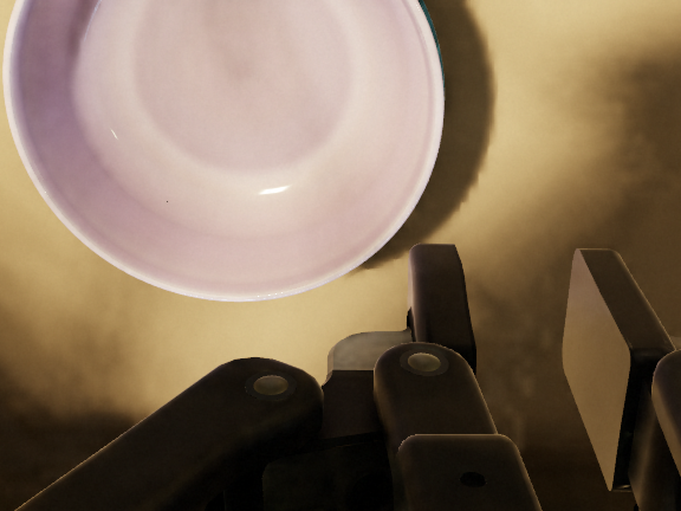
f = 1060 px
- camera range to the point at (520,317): 356mm
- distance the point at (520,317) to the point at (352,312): 56mm
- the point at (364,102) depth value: 312mm
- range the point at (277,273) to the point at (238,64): 62mm
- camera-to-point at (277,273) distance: 307mm
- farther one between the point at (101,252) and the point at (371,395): The point at (101,252)
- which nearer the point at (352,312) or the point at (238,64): The point at (238,64)
